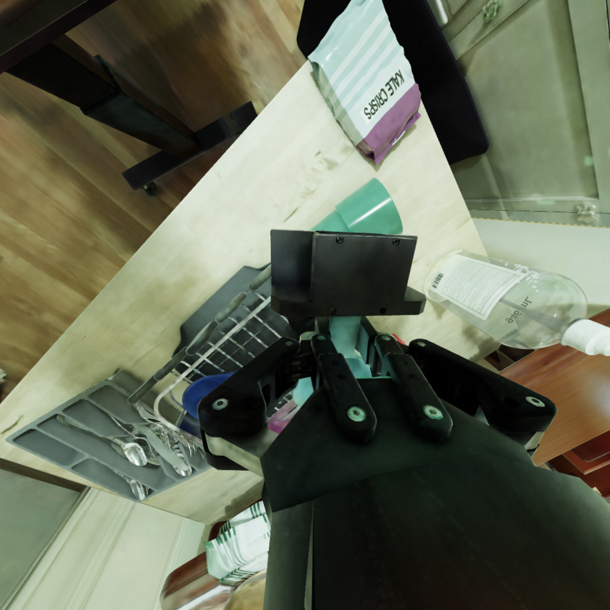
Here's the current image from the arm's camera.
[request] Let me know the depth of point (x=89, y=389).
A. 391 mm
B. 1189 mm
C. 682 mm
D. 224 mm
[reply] A. 391 mm
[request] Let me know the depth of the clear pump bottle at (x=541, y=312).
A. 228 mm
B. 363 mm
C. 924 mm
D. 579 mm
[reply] A. 228 mm
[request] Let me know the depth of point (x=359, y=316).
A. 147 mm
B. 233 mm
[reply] A. 147 mm
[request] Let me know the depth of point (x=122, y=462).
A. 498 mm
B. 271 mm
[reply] A. 498 mm
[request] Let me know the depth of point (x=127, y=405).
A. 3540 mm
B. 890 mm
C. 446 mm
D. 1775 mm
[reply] C. 446 mm
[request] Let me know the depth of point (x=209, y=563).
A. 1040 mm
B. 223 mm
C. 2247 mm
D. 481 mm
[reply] D. 481 mm
